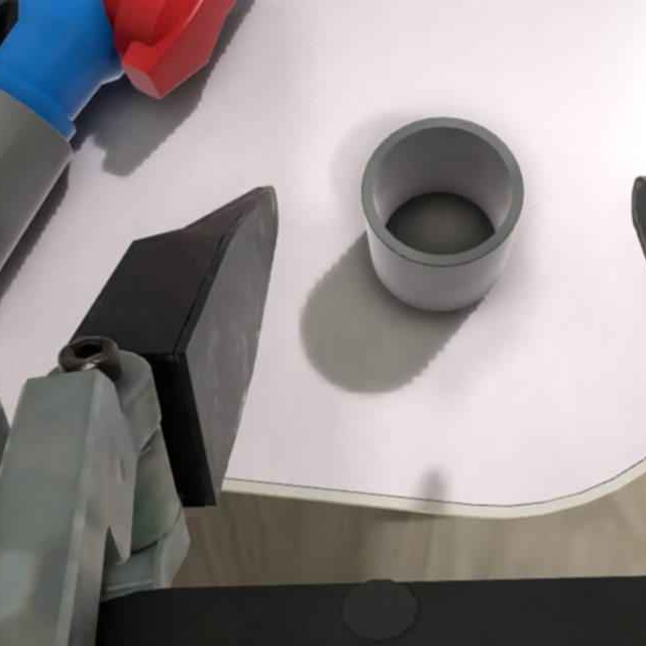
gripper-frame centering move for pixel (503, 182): right 1.3 centimetres; down 1.3 centimetres
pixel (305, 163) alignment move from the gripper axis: left 3.2 centimetres; down 2.1 centimetres
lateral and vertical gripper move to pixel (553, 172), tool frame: right 2.9 centimetres; down 2.2 centimetres
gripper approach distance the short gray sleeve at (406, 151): 4.4 centimetres
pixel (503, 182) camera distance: 17.7 centimetres
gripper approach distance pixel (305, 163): 7.1 centimetres
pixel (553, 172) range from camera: 20.5 centimetres
